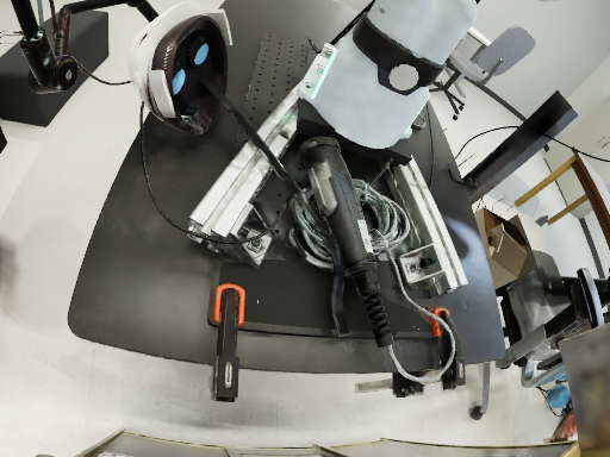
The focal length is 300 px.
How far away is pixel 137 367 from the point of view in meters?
0.76

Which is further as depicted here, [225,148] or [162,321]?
[225,148]

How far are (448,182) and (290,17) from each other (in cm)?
60.9

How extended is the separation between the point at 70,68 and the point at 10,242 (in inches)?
41.53

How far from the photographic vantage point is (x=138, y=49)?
22.3 cm

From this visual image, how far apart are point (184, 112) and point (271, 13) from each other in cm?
55.1

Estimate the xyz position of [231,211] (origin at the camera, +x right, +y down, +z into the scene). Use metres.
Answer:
(-0.070, -0.016, 0.281)

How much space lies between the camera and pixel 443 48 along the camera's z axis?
265mm

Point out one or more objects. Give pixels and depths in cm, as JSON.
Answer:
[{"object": "headset", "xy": [187, 95], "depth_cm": 33.1}, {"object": "black cylinder", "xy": [324, 173], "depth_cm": 33.4}, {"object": "grey cable", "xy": [373, 195], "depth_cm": 39.0}]

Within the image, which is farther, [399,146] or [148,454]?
[148,454]

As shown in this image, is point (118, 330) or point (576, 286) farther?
point (576, 286)

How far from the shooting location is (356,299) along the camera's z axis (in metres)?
0.33

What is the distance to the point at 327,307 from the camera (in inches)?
12.29

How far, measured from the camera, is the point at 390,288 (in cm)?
35.4

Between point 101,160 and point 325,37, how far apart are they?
0.99 m

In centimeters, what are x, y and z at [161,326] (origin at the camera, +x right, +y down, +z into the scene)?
(-13.5, 9.3, 25.2)

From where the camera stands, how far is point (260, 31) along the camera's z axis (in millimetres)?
588

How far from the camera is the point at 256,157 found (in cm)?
34.1
